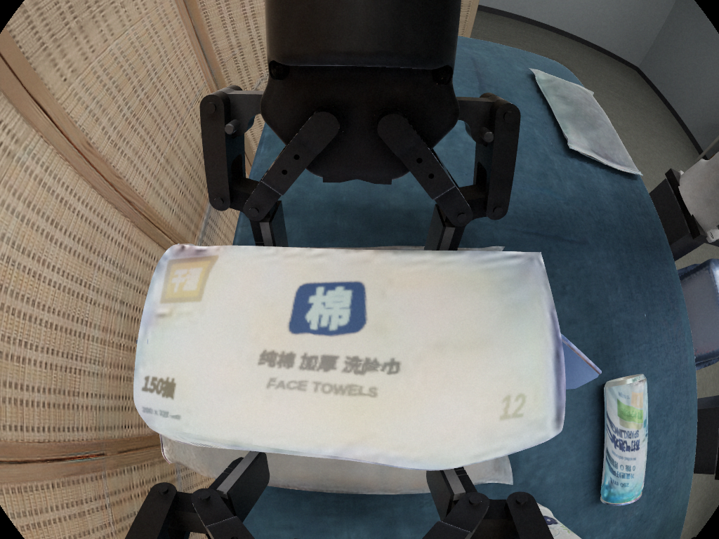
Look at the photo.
Could you estimate how far the light blue drink can at pixel (621,434) is from the camera, in centimetres? -> 18.7
please estimate depth for the point at (158,341)
Give it in centimetres. -> 12.3
Any idea how far the light blue drink can at pixel (621,434) is from the point at (510,353), in centimetres? -> 25.6
Is the separation between the point at (623,396) and the camera under 8.5 cm? Answer yes or no. -> No.
What depth would a depth sensor at the camera report for the point at (486,332), in centimetres? -> 12.0
